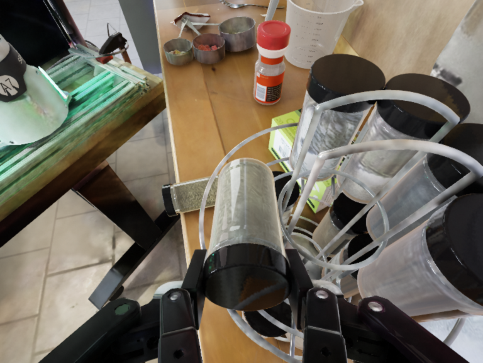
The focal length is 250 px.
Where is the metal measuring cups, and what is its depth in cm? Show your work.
Location: (246, 28)
Opposite edges: (168, 40), (255, 40)
Apparent size = 255 − 168 = 87 px
Real size ≈ 19.6 cm
Distance from the camera = focal length × real size ÷ apparent size = 250 × 19.6 ÷ 87 = 56.3 cm
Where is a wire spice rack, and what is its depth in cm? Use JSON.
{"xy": [313, 269], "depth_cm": 30.7}
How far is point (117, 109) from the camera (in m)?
0.603
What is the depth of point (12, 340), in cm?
102.1
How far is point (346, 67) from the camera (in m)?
0.154
